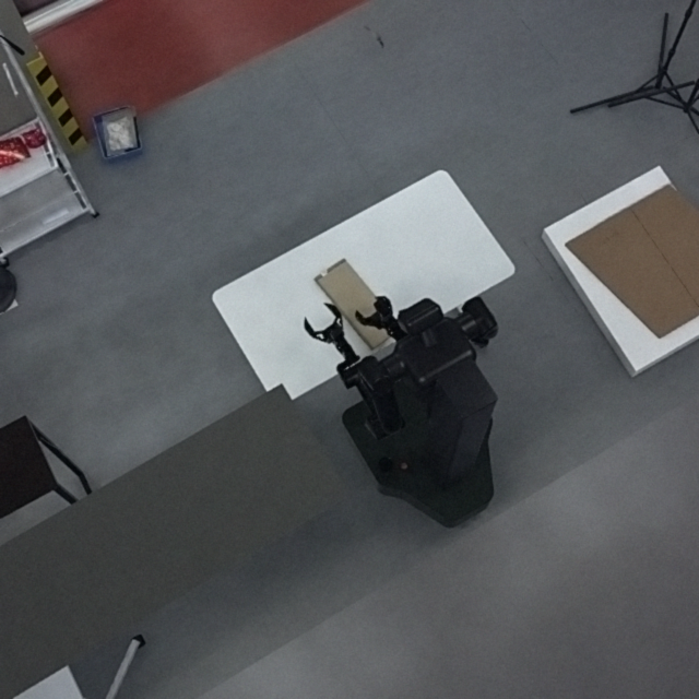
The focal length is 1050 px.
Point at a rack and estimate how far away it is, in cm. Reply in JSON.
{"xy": [27, 177], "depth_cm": 514.1}
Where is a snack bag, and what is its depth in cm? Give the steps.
Location: (18, 153)
Endpoints: (7, 138), (16, 163)
Apparent size = sqrt((16 - 7)^2 + (163 - 138)^2) = 27 px
True size ≈ 13.7 cm
Distance = focal length * true size / apparent size = 1050 * 13.7 / 27 = 532.8 cm
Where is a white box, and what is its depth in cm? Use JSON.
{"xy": [628, 333], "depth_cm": 515.5}
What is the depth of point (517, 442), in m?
5.08
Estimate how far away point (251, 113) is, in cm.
577.9
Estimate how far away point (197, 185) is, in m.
5.63
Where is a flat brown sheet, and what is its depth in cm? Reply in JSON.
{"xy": [614, 249], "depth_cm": 530.7}
